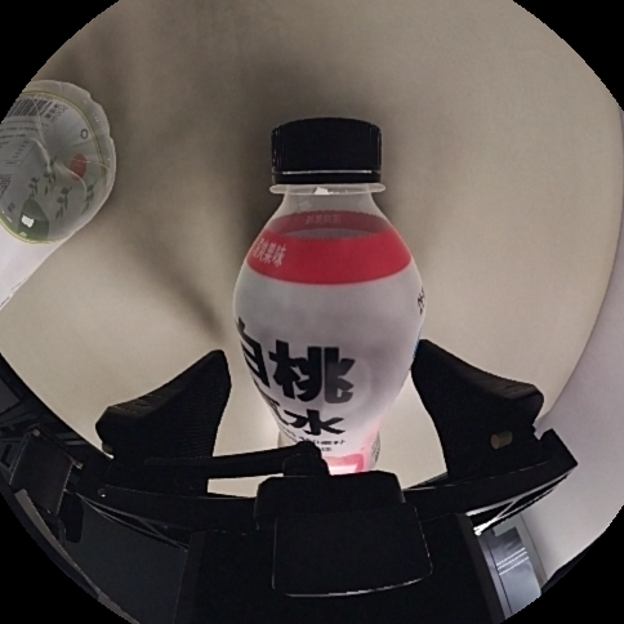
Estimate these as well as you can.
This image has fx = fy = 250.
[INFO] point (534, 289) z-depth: 14.6 cm.
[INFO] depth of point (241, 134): 8.1 cm.
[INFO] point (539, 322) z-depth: 17.0 cm.
